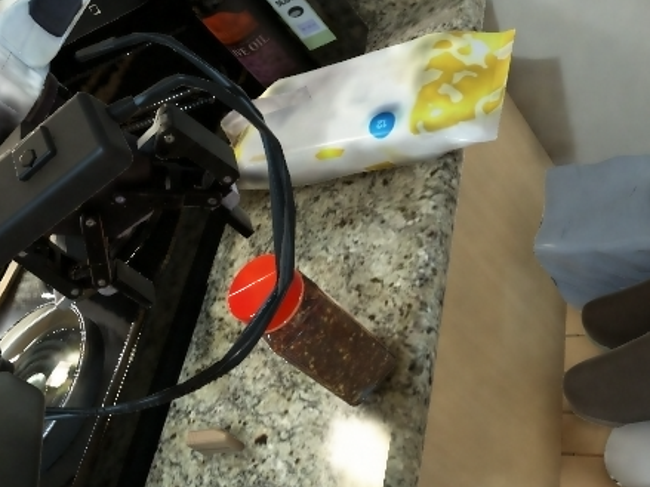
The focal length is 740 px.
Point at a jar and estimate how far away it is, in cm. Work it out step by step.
Position in the image: (314, 344)
Opposite edges: (300, 370), (349, 312)
Size in pixels = √((349 − 300)² + (370 − 312)²) = 76 px
Real size ≈ 5.8 cm
Depth = focal length × real size ÷ size in pixels = 740 × 5.8 ÷ 76 = 56.5 cm
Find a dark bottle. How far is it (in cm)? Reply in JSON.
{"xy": [320, 12], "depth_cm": 83.8}
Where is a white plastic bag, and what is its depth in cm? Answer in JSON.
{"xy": [459, 95], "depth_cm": 69.2}
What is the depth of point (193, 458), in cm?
70.1
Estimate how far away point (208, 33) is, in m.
0.918
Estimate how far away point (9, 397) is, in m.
0.275
